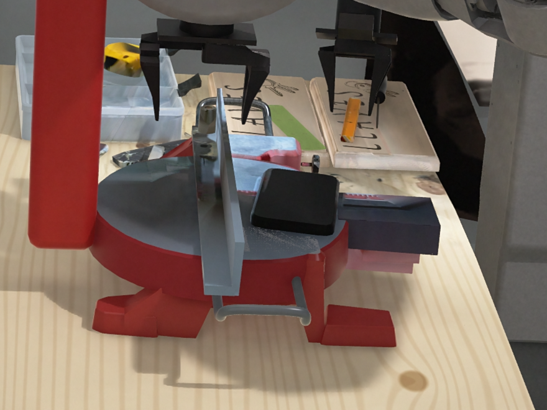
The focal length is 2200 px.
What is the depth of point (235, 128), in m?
2.72
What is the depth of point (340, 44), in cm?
274.8
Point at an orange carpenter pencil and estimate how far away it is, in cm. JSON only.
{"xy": [348, 125], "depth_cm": 273.7}
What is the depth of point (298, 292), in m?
2.15
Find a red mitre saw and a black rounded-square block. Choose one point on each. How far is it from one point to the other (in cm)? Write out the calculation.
Red mitre saw: pixel (166, 237), depth: about 220.0 cm
Black rounded-square block: pixel (315, 201), depth: about 228.8 cm
Offset in the image plane: about 15.6 cm
Depth offset = 228.8 - 220.0 = 8.8 cm
Straight-line distance = sqrt(offset in the image plane^2 + depth offset^2) = sqrt(15.6^2 + 8.8^2) = 17.9 cm
